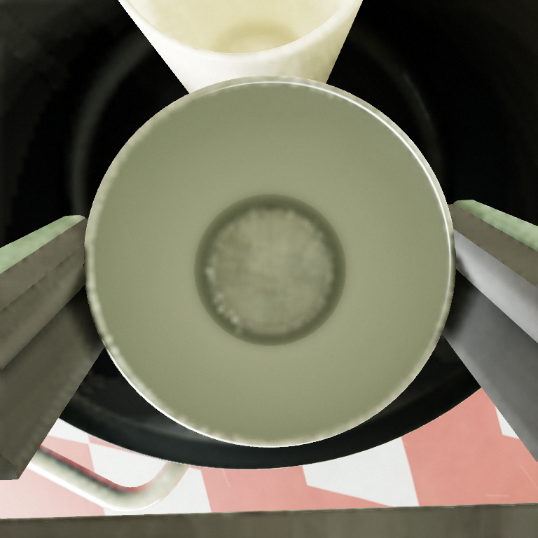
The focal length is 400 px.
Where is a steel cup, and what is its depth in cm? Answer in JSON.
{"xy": [233, 326], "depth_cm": 14.3}
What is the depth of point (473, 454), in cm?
17.6
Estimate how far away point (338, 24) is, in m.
0.089
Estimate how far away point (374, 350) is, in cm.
9.0
